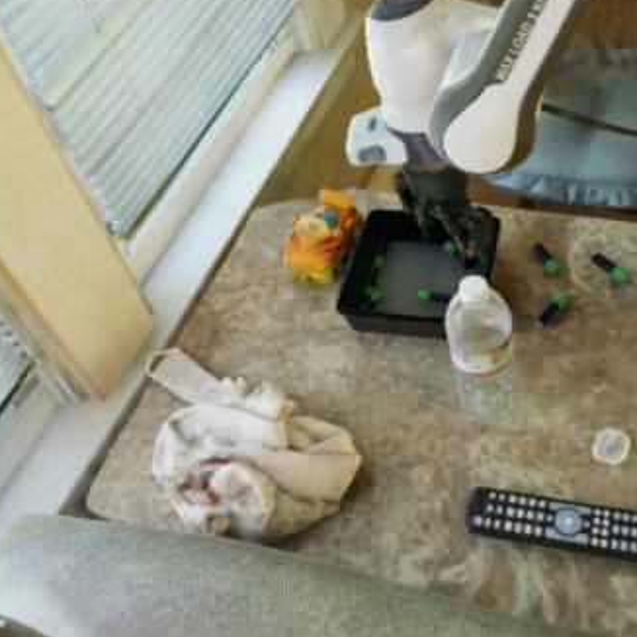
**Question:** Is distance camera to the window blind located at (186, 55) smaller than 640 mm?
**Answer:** No

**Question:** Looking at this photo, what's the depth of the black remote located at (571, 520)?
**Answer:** 809 mm

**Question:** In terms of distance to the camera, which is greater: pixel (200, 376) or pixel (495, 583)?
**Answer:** Pixel (200, 376)

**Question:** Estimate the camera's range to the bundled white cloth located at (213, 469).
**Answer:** 876 mm

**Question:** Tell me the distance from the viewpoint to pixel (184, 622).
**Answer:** 709 mm

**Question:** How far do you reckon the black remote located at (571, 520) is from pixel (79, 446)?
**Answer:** 597 mm

